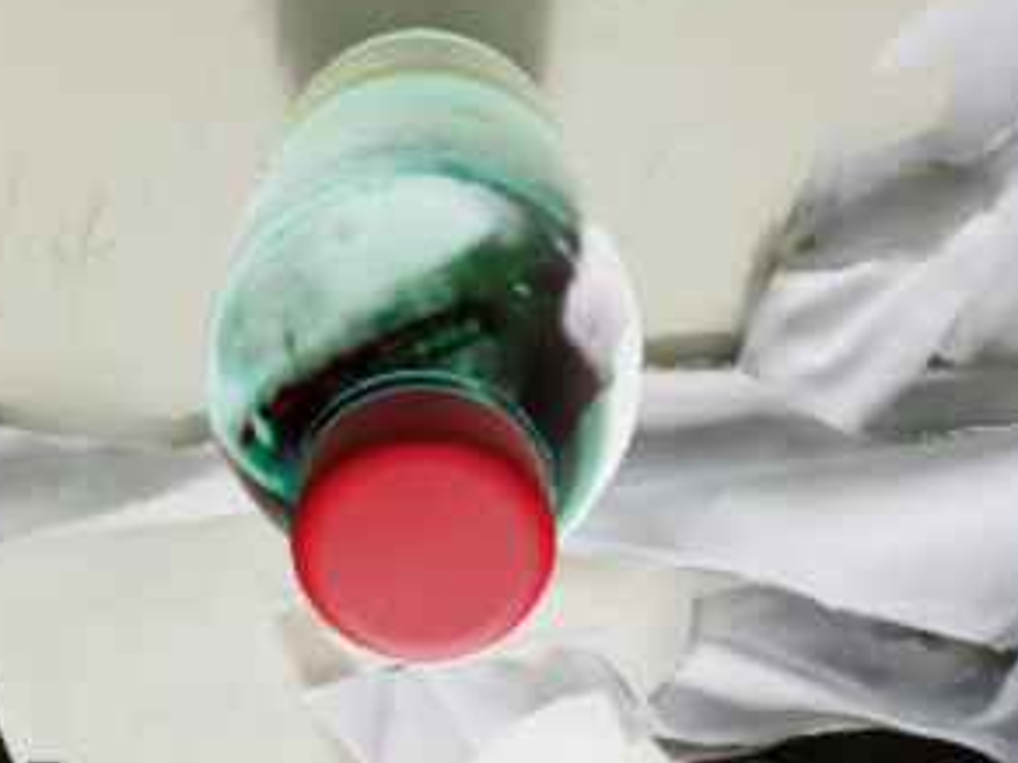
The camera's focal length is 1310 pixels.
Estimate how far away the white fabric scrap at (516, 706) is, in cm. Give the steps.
Actual size ≈ 8.6 cm
Endpoints: (353, 753), (622, 676)
Size in the image = √((622 − 353)² + (753 − 676)²) = 280 px
Depth = focal length × actual size ÷ size in the image = 1310 × 8.6 ÷ 280 = 40.2 cm
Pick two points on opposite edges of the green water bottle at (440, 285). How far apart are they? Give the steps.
Actual size ≈ 5.9 cm
Endpoints: (213, 285), (629, 285)
Size in the image = 629 − 213 = 416 px
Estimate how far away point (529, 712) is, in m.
0.40
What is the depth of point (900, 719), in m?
0.36
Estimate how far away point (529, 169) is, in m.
0.19
